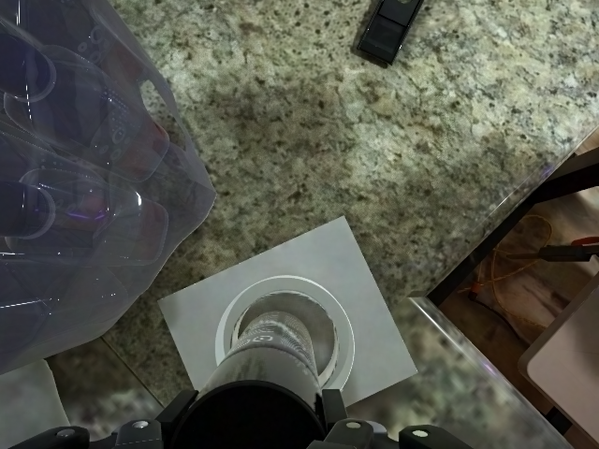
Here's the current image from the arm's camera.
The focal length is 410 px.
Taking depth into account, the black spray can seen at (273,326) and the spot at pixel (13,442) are 19.5cm apart.
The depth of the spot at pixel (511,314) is 121.6cm.
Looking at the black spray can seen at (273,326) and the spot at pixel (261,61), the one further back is the spot at pixel (261,61).
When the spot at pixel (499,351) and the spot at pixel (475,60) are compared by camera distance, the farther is the spot at pixel (499,351).
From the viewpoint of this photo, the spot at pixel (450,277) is 113.7cm away.
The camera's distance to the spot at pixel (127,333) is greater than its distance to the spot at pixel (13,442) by 11.8cm.
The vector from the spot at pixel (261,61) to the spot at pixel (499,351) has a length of 116.0cm.
